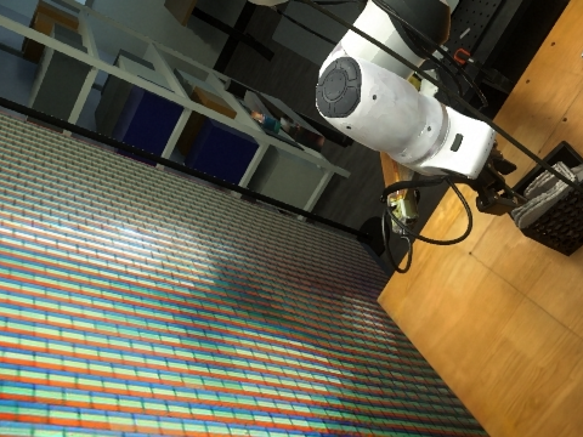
Operator: Can you tell me whether the point at (x=392, y=26) or the point at (x=439, y=250) is closer to the camera?
A. the point at (x=392, y=26)
B. the point at (x=439, y=250)
Robot: A.
Operator: How far does the point at (x=507, y=220) lie from the point of view of this shot?
A. 21.7 inches
B. 39.1 inches
C. 12.1 inches
Robot: B.
Operator: Measure the straight-line distance from the point at (x=501, y=364) to the point at (x=507, y=220).
A. 10.4 inches
B. 15.5 inches
Robot: A.
Operator: For the point at (x=448, y=205) and the point at (x=501, y=364), how much farther from the camera is the first?
A. 4.1 inches
B. 7.9 inches
C. 2.1 inches
D. 15.2 inches
Robot: B.
Operator: Of the two, the point at (x=50, y=119) and the point at (x=63, y=49), which is closest to the camera?
A. the point at (x=63, y=49)
B. the point at (x=50, y=119)
Robot: B.
